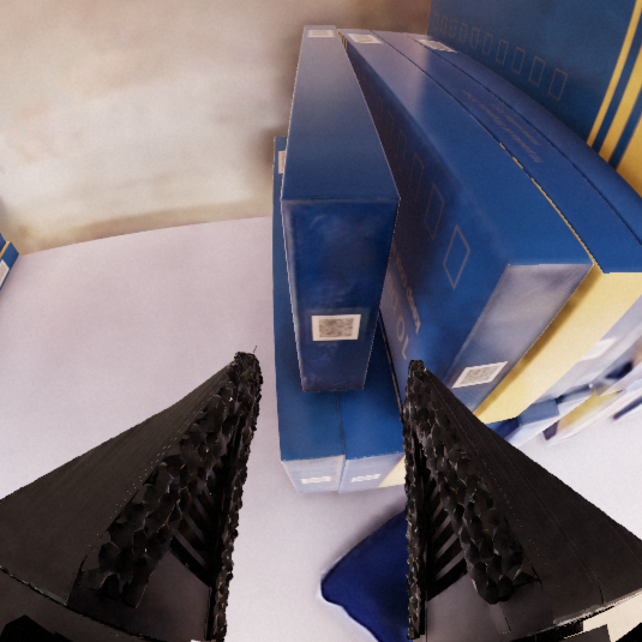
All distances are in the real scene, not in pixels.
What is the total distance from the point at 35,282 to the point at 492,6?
507 mm

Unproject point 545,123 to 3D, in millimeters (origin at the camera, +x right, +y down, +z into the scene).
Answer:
(94, -84, 115)

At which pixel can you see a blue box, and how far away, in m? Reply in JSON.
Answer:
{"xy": [345, 261], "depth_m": 0.090}

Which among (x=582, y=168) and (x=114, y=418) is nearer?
(x=582, y=168)

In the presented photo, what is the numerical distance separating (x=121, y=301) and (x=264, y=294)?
0.146 m

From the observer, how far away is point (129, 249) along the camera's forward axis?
36.0 cm

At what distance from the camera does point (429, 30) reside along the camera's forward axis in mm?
229

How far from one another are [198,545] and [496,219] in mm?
101

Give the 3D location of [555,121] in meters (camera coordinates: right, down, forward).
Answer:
(0.103, -0.089, 0.118)

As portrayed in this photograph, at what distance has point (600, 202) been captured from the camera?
0.080m

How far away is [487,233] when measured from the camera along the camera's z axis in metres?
0.069

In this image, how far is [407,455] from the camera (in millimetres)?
91

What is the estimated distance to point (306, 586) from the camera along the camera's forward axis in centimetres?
18.3

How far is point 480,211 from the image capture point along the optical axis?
7.2 centimetres

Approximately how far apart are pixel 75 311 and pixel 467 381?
363mm

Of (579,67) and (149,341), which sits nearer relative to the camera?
(579,67)

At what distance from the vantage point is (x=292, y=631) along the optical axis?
164mm
